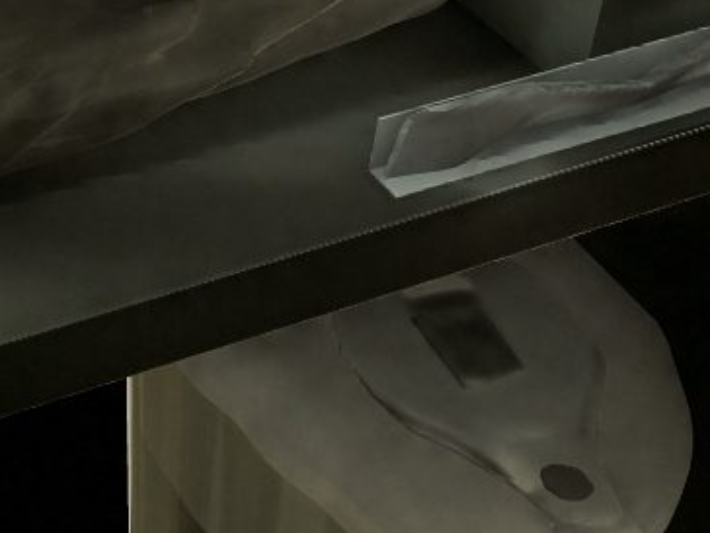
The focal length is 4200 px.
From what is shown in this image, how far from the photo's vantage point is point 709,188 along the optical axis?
3.726 ft

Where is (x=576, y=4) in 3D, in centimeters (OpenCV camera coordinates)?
(5.8, -6.9, 110.7)

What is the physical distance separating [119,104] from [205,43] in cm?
2.6

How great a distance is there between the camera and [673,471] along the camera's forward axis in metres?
1.302

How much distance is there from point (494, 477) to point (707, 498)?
11.6 cm

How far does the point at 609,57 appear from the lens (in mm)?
1108

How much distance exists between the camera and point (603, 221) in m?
1.118

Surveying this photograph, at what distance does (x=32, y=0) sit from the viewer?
3.287 ft

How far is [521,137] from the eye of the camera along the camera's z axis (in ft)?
3.614

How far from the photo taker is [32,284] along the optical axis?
1.029 meters

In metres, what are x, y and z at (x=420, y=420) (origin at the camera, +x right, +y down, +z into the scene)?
(0.020, 0.047, 1.290)

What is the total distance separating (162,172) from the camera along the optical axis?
1071 millimetres

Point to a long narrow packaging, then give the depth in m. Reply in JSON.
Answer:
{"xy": [570, 90], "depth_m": 1.094}
